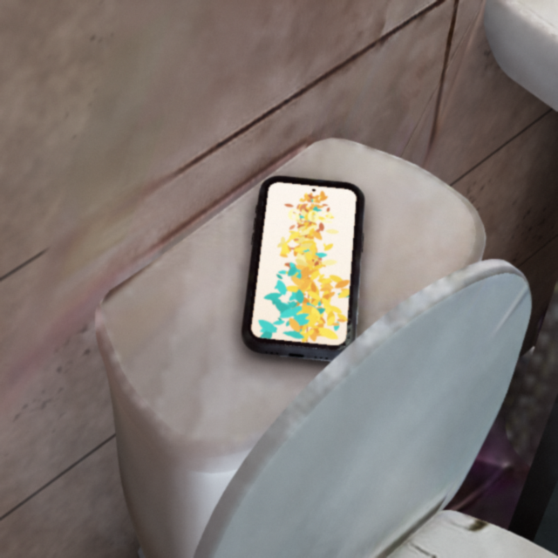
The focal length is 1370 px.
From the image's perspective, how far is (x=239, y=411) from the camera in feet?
3.191

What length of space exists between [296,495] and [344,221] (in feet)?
0.708

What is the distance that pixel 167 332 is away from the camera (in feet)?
3.321

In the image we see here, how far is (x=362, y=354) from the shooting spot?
922 millimetres

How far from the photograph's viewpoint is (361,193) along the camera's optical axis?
108.3 cm

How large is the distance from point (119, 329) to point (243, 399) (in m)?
0.110

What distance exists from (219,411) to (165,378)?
48 millimetres

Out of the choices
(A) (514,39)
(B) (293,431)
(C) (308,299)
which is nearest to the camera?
(B) (293,431)

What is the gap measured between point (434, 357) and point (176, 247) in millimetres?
216

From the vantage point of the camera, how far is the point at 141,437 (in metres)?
1.009

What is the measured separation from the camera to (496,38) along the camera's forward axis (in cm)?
125.5

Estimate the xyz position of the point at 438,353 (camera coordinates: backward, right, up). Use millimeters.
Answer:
(-1024, 119, -56)

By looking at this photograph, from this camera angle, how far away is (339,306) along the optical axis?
1.016 metres

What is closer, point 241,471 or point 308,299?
point 241,471

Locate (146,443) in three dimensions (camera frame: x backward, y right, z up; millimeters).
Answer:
(-1007, -97, -121)

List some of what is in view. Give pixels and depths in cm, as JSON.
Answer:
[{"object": "smartphone", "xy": [303, 311], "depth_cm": 101.1}, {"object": "white toilet lid", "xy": [329, 445], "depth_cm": 98.1}]

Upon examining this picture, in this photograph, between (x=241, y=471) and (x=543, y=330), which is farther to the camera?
(x=543, y=330)

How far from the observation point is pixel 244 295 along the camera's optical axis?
103.5 centimetres
